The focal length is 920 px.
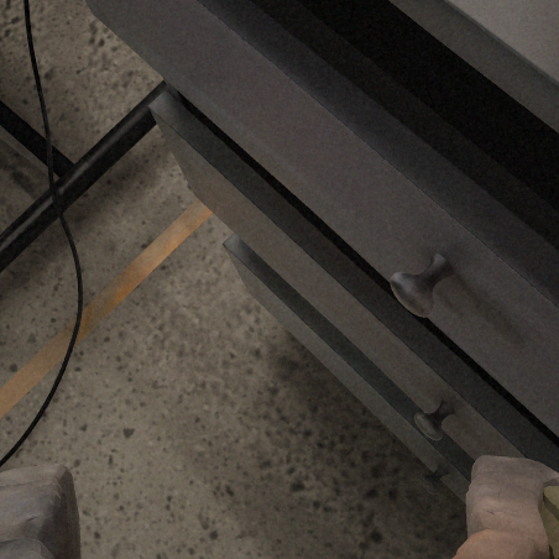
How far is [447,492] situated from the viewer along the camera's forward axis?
1.048m

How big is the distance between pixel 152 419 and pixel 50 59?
1.886 feet

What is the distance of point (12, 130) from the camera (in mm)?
1231

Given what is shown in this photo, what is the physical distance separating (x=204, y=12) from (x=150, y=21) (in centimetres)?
9.4

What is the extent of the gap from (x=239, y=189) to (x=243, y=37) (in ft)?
0.843

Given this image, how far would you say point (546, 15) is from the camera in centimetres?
23.0

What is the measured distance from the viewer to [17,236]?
1.169m

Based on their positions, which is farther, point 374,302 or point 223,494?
point 223,494

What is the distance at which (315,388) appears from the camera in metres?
1.122

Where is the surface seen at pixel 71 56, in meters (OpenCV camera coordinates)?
(-0.303, -0.325, 1.373)

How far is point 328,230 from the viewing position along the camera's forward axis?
644mm

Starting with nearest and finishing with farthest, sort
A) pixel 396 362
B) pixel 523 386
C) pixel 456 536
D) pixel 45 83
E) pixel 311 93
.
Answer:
pixel 311 93
pixel 523 386
pixel 396 362
pixel 456 536
pixel 45 83

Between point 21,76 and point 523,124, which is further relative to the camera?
point 21,76

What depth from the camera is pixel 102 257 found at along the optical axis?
4.069 feet

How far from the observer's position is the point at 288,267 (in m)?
0.723

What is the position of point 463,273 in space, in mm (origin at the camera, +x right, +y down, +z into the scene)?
(78, -2, 387)

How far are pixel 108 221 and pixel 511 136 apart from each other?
0.853 metres

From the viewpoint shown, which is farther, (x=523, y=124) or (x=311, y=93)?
(x=523, y=124)

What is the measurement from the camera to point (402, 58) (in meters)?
0.512

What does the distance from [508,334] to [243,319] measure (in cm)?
79.1

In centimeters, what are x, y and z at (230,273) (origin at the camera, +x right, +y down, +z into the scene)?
(-6.3, -0.7, 119.9)

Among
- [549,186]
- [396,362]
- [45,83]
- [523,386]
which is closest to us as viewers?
[523,386]

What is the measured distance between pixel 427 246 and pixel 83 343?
866 mm
